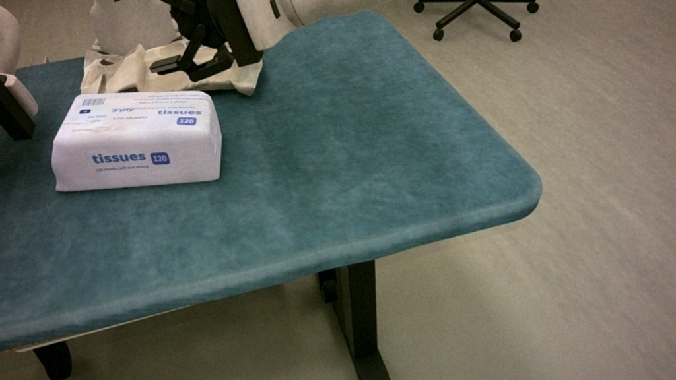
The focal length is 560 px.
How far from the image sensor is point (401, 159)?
0.81 meters

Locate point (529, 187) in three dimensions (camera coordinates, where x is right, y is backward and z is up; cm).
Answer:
(25.3, -74.5, 0.4)

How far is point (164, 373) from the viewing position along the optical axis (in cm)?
141.7

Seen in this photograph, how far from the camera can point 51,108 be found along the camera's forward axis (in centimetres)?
98.7

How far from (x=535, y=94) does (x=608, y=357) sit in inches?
49.81

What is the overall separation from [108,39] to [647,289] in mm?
1467

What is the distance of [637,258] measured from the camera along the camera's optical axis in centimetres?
161.1

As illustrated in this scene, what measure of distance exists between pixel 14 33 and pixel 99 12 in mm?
278

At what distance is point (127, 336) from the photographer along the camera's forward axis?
1512mm

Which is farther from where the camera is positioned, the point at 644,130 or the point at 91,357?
the point at 644,130

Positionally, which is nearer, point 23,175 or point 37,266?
point 37,266

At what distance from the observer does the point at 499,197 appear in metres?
0.73

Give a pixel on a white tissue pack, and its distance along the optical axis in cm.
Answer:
[150,122], 76.2 cm

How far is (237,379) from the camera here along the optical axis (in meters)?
1.39

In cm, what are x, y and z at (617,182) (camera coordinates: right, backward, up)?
(92.9, -187.1, 2.5)

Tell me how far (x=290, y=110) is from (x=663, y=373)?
3.594ft

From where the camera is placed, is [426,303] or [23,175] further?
[426,303]

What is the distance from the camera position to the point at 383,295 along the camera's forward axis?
1.56 m
